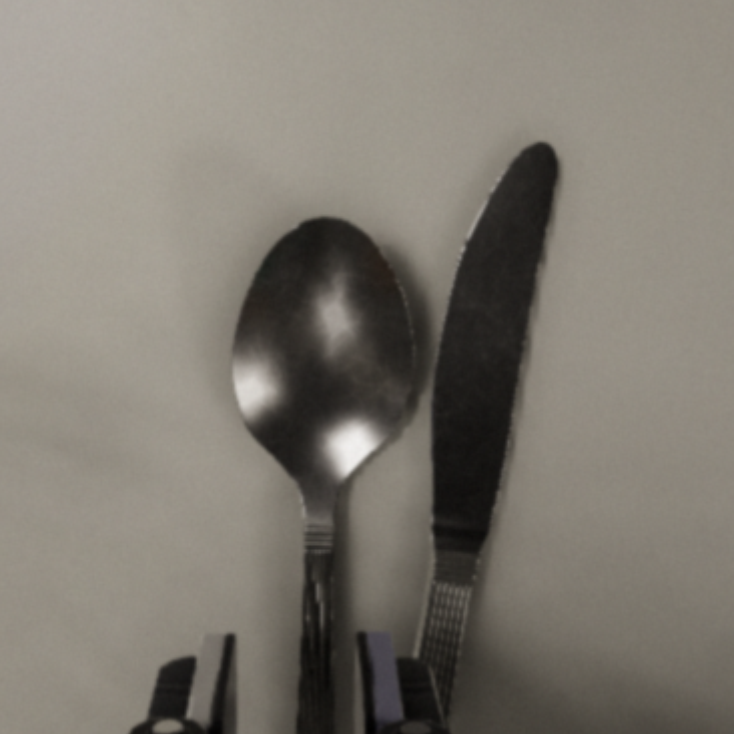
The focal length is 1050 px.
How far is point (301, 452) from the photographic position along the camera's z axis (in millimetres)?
244

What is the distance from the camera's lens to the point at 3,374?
240 mm

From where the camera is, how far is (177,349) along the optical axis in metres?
0.241

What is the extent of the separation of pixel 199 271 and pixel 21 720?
0.119 meters

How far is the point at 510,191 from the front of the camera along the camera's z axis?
0.236 meters

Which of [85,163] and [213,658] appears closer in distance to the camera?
[213,658]

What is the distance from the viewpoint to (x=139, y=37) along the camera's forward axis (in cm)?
22.9

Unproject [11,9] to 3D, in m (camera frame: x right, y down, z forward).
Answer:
(-0.078, -0.079, 0.226)

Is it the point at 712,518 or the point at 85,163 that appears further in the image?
the point at 712,518

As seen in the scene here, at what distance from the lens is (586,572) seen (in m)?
0.256

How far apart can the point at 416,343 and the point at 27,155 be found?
0.321 feet

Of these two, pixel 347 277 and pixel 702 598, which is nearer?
pixel 347 277

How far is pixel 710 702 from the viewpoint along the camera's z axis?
10.38 inches

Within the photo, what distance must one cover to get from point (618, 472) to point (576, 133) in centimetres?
7.9

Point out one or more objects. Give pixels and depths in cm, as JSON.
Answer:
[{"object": "silver knife", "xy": [500, 255], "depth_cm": 23.7}, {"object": "silver spoon", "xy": [355, 380], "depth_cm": 24.2}]

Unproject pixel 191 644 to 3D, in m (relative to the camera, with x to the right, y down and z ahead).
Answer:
(-0.043, 0.067, 0.254)

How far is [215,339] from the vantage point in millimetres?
241

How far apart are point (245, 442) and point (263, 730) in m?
0.073
